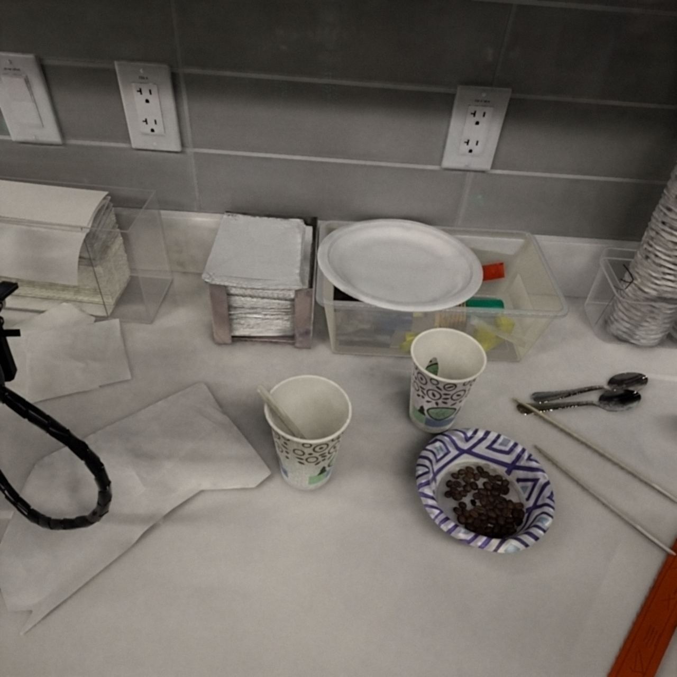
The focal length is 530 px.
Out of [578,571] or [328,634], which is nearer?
[328,634]

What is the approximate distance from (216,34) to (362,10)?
0.179 meters

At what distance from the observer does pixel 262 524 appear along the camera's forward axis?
0.572m

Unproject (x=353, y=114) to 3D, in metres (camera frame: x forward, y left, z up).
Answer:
(0.711, -0.020, 0.299)

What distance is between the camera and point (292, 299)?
27.89 inches

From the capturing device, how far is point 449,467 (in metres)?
0.630

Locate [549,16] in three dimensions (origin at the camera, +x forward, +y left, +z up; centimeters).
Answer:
(62.7, -24.9, 38.0)

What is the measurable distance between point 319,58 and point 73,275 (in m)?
0.410

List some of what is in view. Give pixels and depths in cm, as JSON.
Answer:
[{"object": "flat napkins", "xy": [51, 369], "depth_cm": 70.0}, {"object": "clear cup holder", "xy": [616, 305], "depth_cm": 77.5}, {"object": "white paper plate", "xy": [427, 265], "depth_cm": 76.1}, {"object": "paper towel", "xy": [18, 254], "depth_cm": 65.9}]

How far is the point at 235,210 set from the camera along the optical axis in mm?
815

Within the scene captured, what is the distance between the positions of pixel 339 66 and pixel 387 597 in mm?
618

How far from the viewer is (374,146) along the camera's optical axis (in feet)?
2.431

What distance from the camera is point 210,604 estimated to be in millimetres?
511

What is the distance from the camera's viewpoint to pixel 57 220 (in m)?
0.686

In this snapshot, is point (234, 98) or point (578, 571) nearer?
point (578, 571)

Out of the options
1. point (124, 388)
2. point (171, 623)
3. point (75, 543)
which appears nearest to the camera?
point (171, 623)

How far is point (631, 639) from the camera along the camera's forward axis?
20.00 inches

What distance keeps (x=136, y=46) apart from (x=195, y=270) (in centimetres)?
32.9
